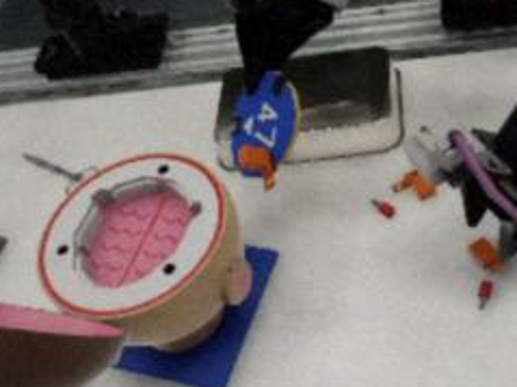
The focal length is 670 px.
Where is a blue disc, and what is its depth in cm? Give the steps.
Position in the image: (260, 115)
Edge pixels: (257, 179), (274, 71)
Span in pixels = sqrt((274 - 257)**2 + (179 - 71)**2) = 109 px
Real span ~ 11.3 cm
Depth = focal length * real span / span in pixels = 670 * 11.3 / 109 = 69.5 cm
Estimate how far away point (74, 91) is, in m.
1.027
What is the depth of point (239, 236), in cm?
62.8
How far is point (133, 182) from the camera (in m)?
0.661
